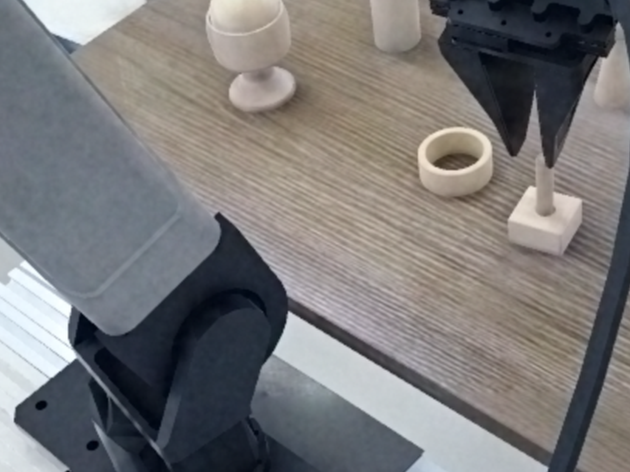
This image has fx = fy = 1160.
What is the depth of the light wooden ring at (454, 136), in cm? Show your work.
Physical span ≈ 4.0 cm
Edge pixels: (418, 161), (492, 161)
Span in pixels = 492 − 418 = 74 px
Distance from the camera = focal length × physical span / span in pixels = 1160 × 4.0 / 74 = 62.7 cm
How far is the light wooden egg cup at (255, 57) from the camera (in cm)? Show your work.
Physical span ≈ 4.0 cm
Edge pixels: (221, 64), (287, 51)
Span in pixels = √((287 − 221)² + (64 − 51)²) = 67 px
Distance from the camera = focal length × physical span / span in pixels = 1160 × 4.0 / 67 = 69.3 cm
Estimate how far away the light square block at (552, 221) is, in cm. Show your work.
Physical span ≈ 3.4 cm
Edge pixels: (514, 211), (577, 229)
Span in pixels = √((577 − 514)² + (229 − 211)²) = 66 px
Distance from the camera = focal length × physical span / span in pixels = 1160 × 3.4 / 66 = 59.8 cm
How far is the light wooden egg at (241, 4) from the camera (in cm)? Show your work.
Physical span ≈ 3.9 cm
Edge pixels: (210, 4), (279, 4)
Span in pixels = 279 − 210 = 69 px
Distance from the camera = focal length × physical span / span in pixels = 1160 × 3.9 / 69 = 65.6 cm
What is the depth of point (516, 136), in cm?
55.1
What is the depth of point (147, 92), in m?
0.734
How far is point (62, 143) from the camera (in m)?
0.355
